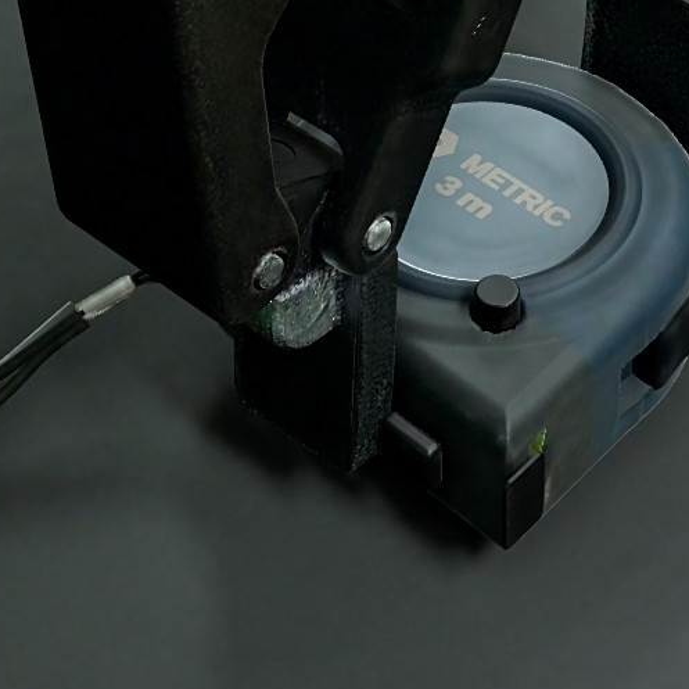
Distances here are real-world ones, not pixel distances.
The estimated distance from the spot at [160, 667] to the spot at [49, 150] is 75 millimetres.
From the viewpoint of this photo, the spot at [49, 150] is 306 millimetres away.
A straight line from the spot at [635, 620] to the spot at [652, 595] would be 5 millimetres long.
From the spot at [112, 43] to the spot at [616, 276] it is 94 millimetres.
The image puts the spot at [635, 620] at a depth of 352 millimetres.
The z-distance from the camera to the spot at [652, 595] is 355 millimetres.
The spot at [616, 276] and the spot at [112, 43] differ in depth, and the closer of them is the spot at [112, 43].
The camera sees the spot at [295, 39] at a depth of 316 millimetres.
